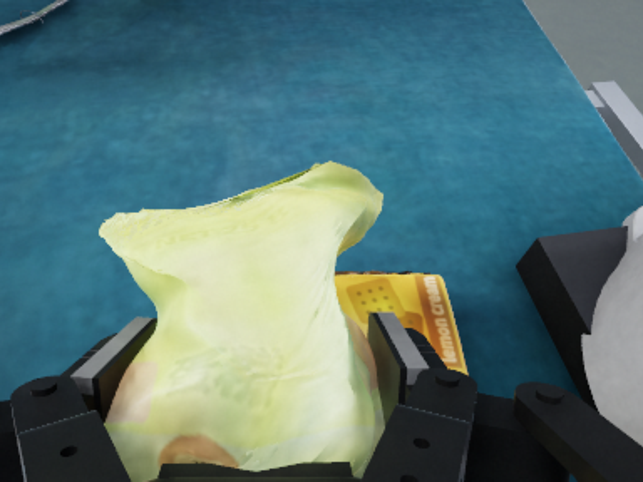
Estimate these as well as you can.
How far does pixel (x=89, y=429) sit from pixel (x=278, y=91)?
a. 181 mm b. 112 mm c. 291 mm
c
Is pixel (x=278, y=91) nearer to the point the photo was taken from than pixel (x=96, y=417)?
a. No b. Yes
a
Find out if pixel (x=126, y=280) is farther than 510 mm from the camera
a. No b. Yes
a
